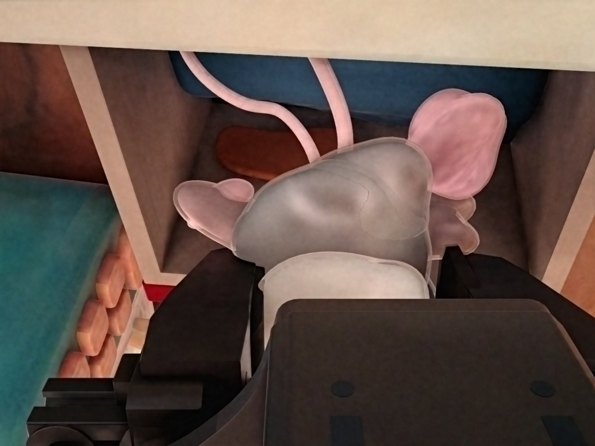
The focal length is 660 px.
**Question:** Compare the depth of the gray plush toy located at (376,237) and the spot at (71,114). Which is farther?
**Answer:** The spot at (71,114).

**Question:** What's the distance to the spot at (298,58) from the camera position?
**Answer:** 6.7 inches.

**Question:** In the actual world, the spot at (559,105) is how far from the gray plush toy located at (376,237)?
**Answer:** 2.9 inches.

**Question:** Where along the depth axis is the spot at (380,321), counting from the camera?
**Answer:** 2.4 inches.

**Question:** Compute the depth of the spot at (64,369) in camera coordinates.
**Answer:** 8.6 inches.

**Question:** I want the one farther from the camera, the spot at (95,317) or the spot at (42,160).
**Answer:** The spot at (42,160).

